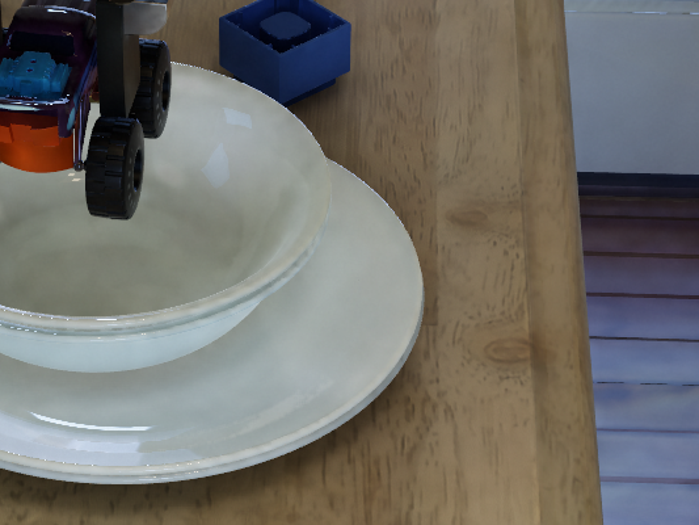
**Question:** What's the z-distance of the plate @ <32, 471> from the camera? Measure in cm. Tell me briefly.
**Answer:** It's 79.5 centimeters away.

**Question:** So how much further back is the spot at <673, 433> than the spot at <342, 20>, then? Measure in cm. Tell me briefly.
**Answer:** 128.2 centimeters behind.

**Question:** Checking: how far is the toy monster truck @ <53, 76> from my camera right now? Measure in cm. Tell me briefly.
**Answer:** 76.1 centimeters, roughly.

